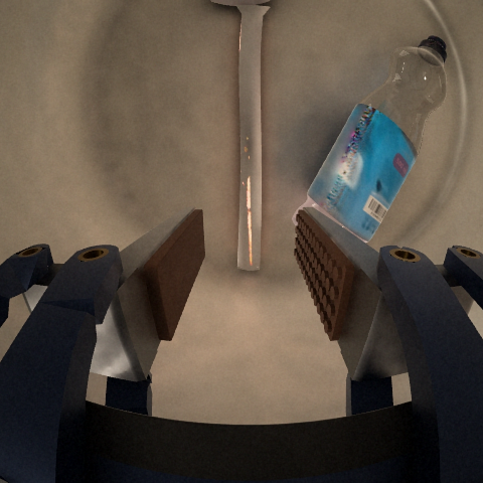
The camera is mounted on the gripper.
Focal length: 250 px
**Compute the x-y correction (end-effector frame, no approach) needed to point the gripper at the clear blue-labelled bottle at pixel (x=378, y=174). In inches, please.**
right 3.5 inches, up 0.9 inches

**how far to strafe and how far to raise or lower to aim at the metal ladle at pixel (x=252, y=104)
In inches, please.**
right 0.1 inches, up 2.8 inches

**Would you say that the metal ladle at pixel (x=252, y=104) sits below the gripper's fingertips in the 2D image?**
no

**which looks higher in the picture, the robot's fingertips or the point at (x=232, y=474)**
the robot's fingertips

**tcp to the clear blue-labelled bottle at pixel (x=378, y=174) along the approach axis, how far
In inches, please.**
2.4 inches

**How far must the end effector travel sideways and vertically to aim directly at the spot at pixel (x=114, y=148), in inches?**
left 4.8 inches, up 1.8 inches

